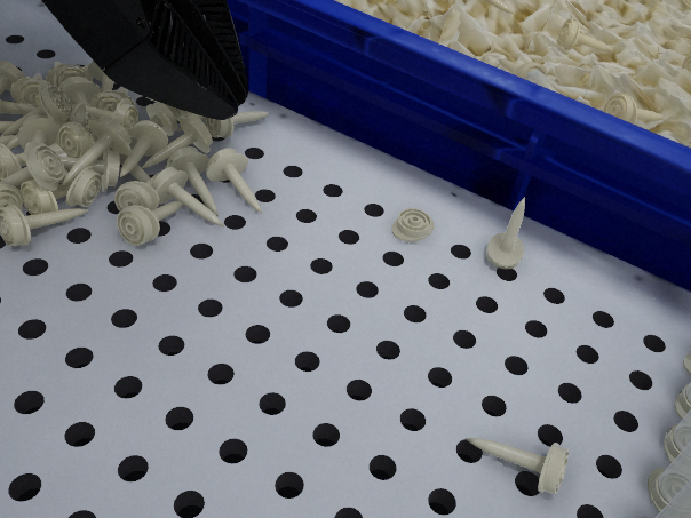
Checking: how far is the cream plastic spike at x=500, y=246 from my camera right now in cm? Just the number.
34.2
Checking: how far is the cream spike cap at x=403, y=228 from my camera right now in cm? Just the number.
34.7
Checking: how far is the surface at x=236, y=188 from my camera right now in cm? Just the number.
35.8
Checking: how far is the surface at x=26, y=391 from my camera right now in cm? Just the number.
27.2
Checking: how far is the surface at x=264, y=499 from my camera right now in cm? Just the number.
25.0
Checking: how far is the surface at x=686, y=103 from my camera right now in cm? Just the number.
38.7
